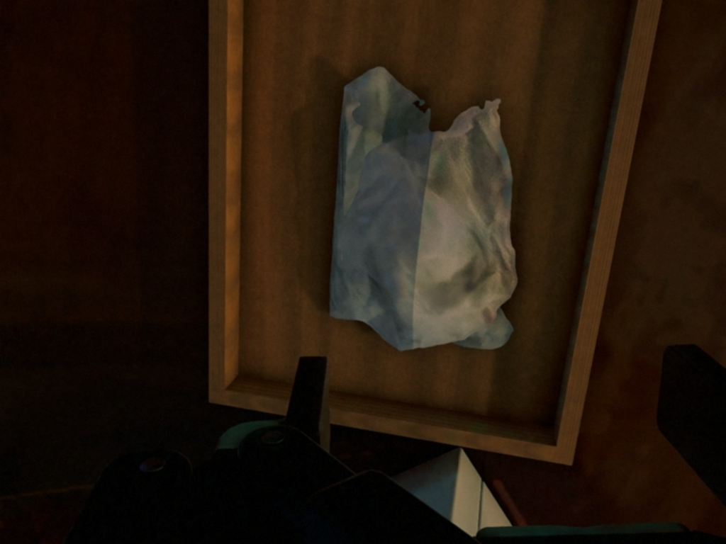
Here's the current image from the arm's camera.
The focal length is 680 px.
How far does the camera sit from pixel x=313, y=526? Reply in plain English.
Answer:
It's about 3.8 in away.
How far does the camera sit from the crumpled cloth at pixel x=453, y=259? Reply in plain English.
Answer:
It's about 11.0 in away.
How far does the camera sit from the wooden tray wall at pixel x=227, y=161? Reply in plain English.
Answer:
It's about 11.4 in away.
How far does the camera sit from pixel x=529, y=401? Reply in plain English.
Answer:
It's about 12.3 in away.
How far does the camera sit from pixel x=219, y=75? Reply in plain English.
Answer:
It's about 11.0 in away.
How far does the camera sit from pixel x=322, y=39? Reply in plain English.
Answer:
It's about 11.1 in away.
